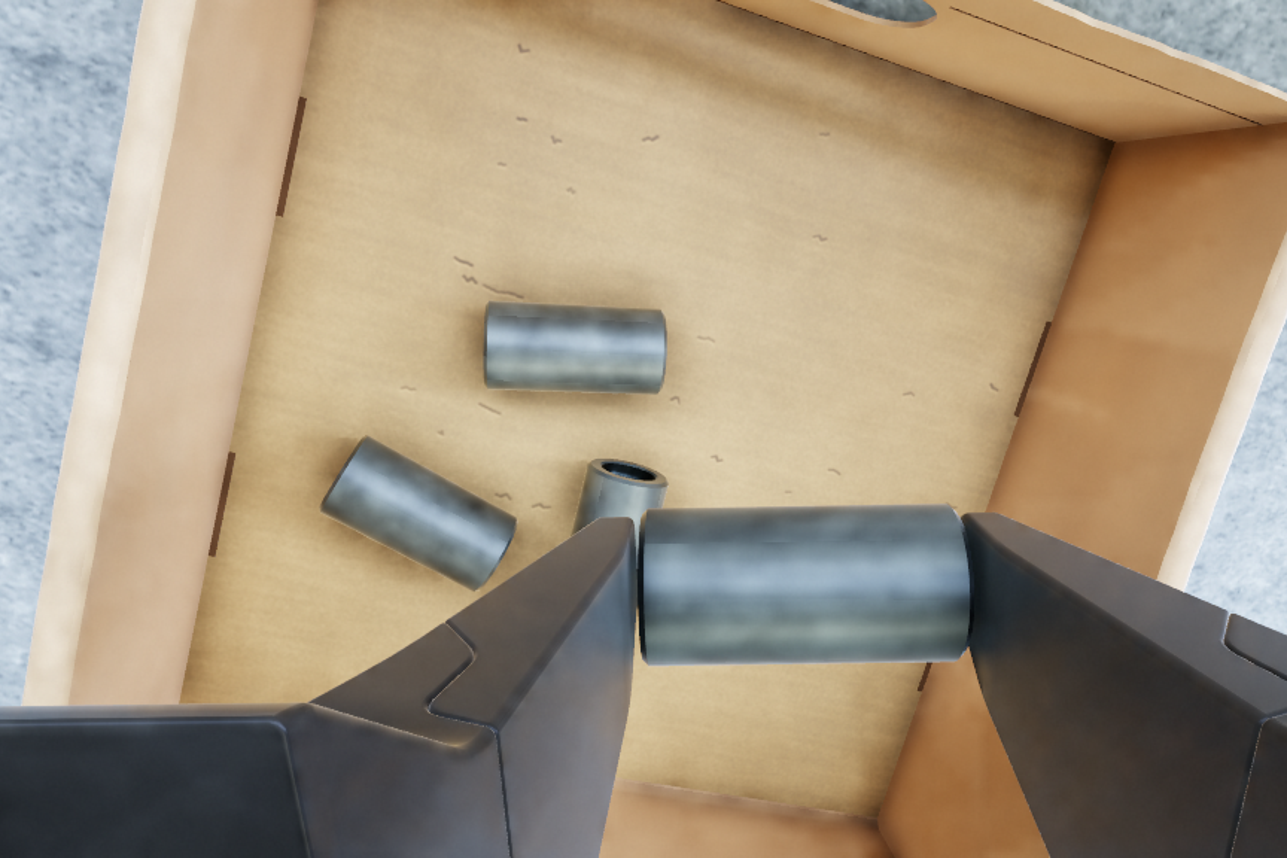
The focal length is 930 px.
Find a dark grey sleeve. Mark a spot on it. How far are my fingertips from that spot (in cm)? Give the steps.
Where the fingertips would meet: pixel (778, 558), depth ≈ 11.0 cm
Dark grey sleeve: pixel (907, 587), depth ≈ 9.8 cm
Forward = object depth − fingertip depth = 9.8 − 11.0 = -1.2 cm
Right of the fingertips ≈ 1.3 cm
Down from the fingertips ≈ 0.1 cm
Straight-line distance = √(forward² + right² + down²) = √((-1.2)² + 1.3² + 0.1²) = 1.8 cm
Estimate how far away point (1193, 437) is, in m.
0.166
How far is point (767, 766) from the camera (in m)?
0.232
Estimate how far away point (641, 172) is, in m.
0.194
